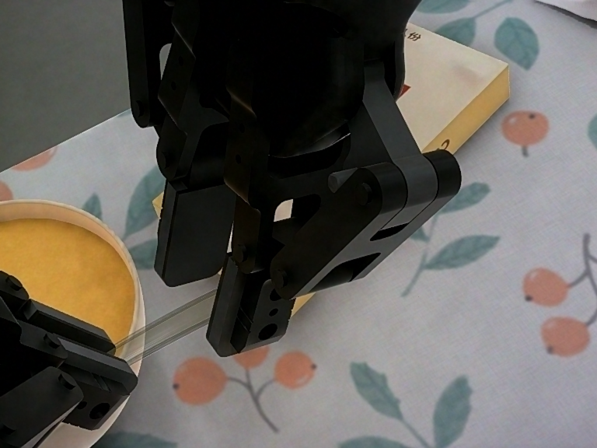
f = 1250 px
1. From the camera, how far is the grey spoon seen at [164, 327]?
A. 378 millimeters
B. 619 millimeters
A
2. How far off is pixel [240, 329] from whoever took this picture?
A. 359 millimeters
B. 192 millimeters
A
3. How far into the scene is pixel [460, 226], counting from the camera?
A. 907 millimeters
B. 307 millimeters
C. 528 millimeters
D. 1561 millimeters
C
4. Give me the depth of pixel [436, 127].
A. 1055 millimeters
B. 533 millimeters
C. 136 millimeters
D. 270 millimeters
B
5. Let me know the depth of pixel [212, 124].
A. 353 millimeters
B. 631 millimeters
A
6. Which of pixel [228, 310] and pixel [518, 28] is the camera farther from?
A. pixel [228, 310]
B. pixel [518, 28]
B
